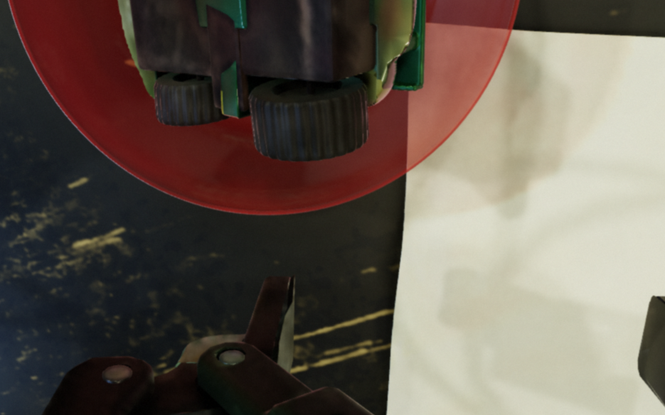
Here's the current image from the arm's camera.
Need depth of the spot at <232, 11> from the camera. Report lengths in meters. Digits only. 0.150
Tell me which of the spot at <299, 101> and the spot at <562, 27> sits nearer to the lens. spot at <299, 101>
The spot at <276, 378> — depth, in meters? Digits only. 0.103
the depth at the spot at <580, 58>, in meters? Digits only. 0.191
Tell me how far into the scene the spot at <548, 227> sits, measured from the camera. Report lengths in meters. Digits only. 0.207
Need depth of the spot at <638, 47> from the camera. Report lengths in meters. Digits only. 0.190
